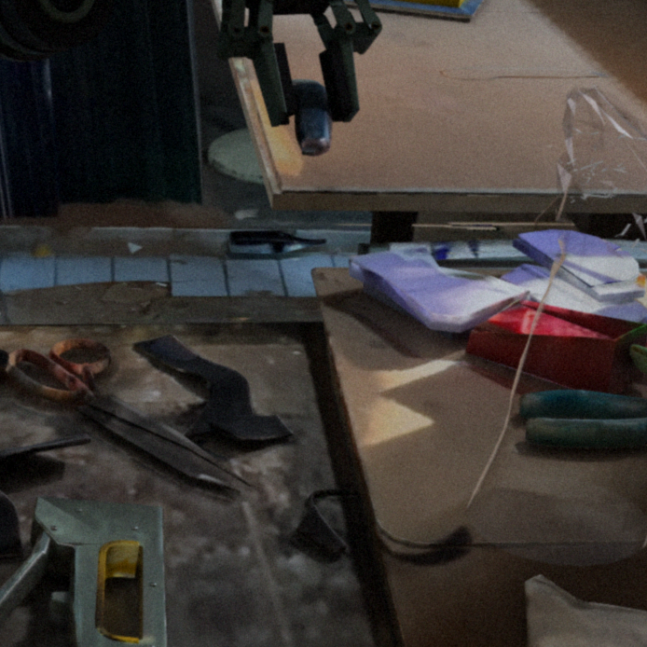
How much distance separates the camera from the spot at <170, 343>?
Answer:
107.8cm.
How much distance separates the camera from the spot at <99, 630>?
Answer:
74.6cm.
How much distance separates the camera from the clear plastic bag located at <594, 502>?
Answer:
83.9cm.
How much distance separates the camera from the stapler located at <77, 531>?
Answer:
82.0cm.
